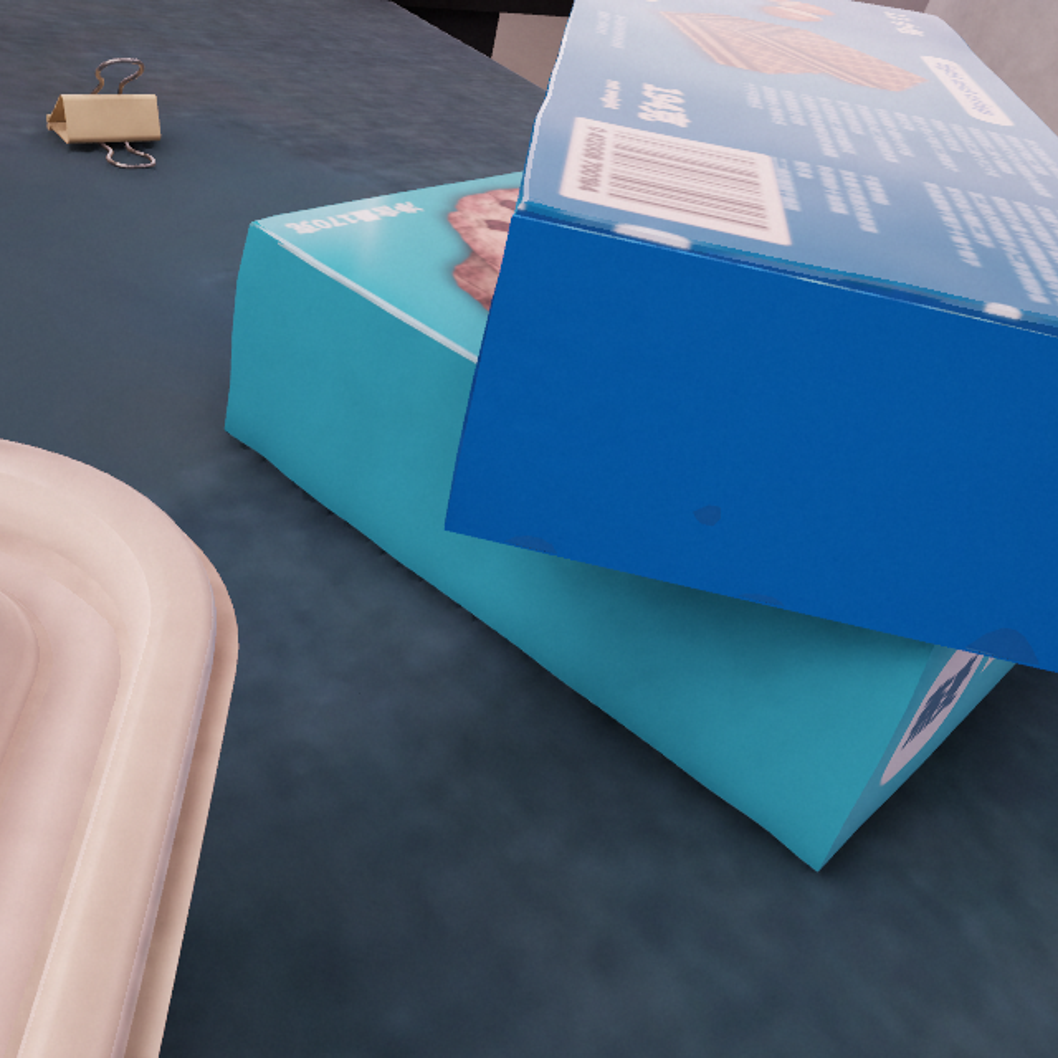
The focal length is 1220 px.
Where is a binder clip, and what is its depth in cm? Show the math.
Location: (75, 126)
Endpoints: (51, 113), (158, 113)
Apparent size = 158 - 51 = 107 px
Real size ≈ 3.4 cm
Depth = focal length × real size / apparent size = 1220 × 3.4 / 107 = 38.8 cm
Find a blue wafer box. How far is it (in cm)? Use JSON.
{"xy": [953, 371], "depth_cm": 14.7}
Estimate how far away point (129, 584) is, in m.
0.120
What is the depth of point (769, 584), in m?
0.168
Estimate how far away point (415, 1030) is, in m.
0.163
